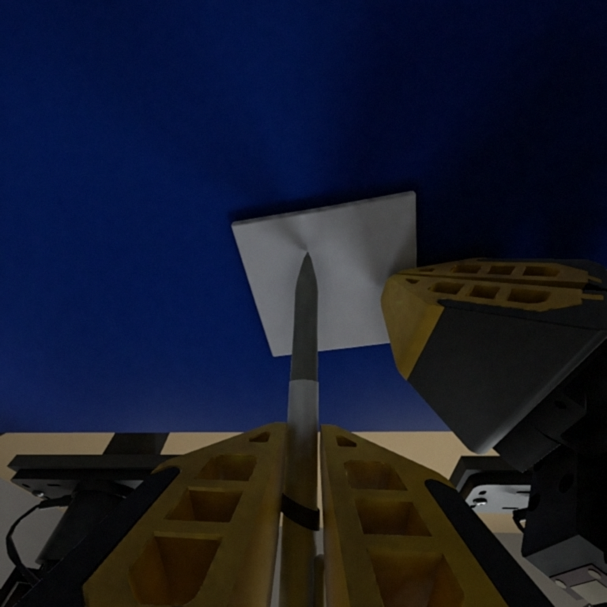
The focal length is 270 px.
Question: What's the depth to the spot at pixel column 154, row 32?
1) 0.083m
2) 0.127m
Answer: 1

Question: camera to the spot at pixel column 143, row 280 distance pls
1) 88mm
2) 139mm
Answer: 2

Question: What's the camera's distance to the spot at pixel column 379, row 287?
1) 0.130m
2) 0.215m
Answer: 1

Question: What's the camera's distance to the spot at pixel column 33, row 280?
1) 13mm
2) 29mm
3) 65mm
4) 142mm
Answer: 4

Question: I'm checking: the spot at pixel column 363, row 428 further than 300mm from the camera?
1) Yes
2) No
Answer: 2

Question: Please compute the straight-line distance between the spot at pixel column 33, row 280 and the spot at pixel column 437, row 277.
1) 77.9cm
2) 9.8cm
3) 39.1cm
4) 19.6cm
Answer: 4

